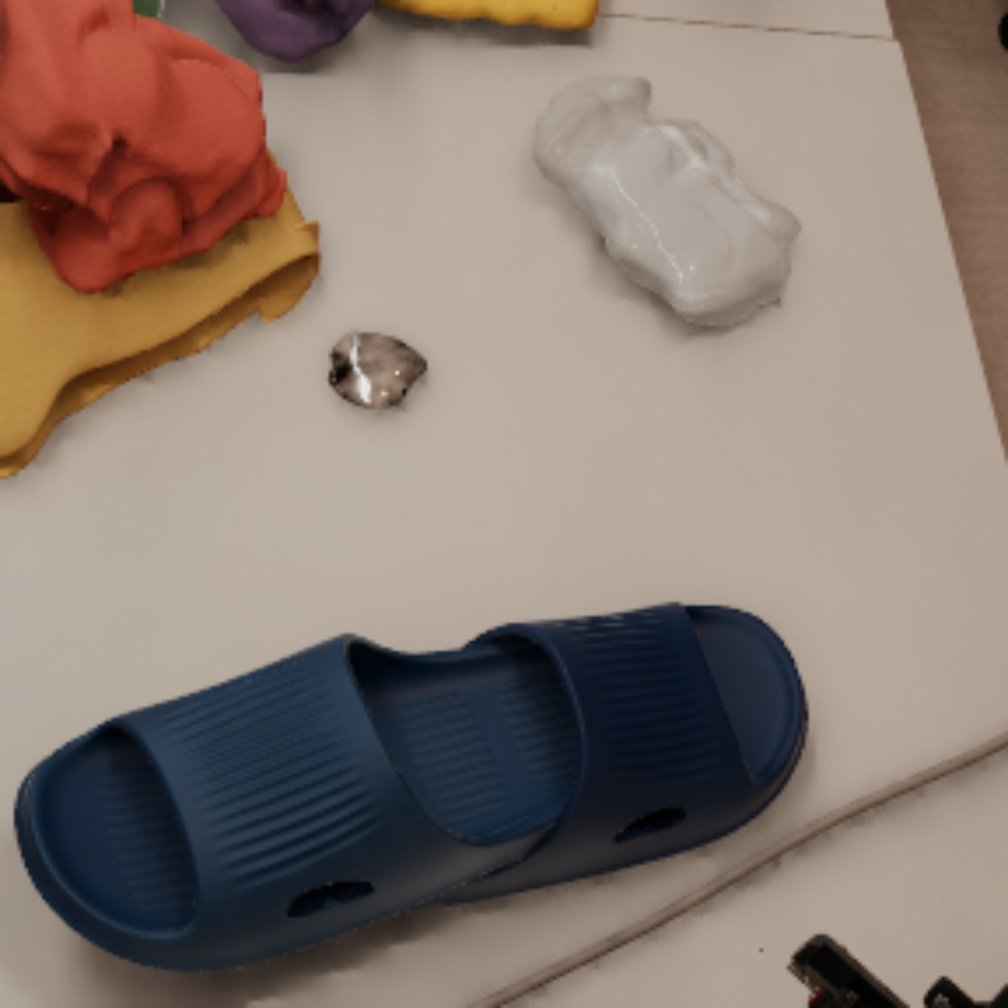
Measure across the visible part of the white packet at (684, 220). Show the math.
True size ~ 17.0 cm
Opposite edges: (554, 95), (768, 300)
Size in the image = sqrt((768 - 554)**2 + (300 - 95)**2) = 296 px
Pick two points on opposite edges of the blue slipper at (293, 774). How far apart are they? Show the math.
True size ~ 11.4 cm
Opposite edges: (255, 668), (350, 930)
Size in the image = sqrt((350 - 255)**2 + (930 - 668)**2) = 279 px
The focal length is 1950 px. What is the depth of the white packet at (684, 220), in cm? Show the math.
Depth = focal length * true size / size in the image = 1950 * 17.0 / 296 = 112.0 cm
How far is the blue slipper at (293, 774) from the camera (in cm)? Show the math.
Depth = focal length * true size / size in the image = 1950 * 11.4 / 279 = 79.7 cm
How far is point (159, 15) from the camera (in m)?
1.126
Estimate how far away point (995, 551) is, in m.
1.018
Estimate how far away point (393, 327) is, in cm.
103.1
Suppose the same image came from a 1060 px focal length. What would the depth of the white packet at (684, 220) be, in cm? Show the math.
Depth = focal length * true size / size in the image = 1060 * 17.0 / 296 = 60.9 cm
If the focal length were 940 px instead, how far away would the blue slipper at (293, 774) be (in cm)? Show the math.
Depth = focal length * true size / size in the image = 940 * 11.4 / 279 = 38.4 cm
